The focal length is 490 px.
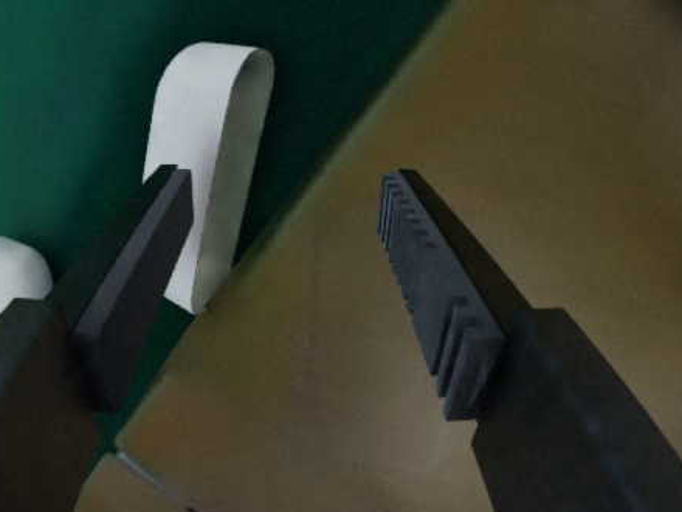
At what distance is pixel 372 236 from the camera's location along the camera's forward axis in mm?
177

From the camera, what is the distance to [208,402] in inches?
8.82

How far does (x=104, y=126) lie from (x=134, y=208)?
0.531 feet

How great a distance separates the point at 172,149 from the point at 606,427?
16.2 centimetres

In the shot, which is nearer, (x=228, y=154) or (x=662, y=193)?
(x=662, y=193)

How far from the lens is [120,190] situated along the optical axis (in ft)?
0.700

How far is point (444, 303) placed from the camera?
0.187 ft

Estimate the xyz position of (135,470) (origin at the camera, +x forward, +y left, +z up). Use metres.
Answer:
(0.261, 0.122, -0.134)

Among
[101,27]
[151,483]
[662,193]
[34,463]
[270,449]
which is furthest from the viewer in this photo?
[151,483]

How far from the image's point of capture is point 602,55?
0.455ft

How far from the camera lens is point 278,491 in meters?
0.239

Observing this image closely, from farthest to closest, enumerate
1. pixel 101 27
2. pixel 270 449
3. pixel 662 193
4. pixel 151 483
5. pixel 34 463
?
1. pixel 151 483
2. pixel 270 449
3. pixel 101 27
4. pixel 662 193
5. pixel 34 463

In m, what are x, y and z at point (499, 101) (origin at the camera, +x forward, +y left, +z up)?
(0.152, -0.054, 0.050)

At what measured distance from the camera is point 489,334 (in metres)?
0.049

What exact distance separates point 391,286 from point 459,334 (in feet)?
0.429

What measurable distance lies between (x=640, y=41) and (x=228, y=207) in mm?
174

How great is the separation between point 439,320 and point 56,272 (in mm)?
250

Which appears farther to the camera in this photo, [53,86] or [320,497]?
[320,497]

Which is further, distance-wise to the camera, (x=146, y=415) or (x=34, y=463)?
(x=146, y=415)

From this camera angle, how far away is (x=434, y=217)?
0.075 metres

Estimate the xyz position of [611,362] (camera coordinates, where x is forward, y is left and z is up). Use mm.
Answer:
(177, -112, -44)

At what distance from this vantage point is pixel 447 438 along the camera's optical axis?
0.205 metres

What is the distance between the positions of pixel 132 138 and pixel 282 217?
0.085 metres
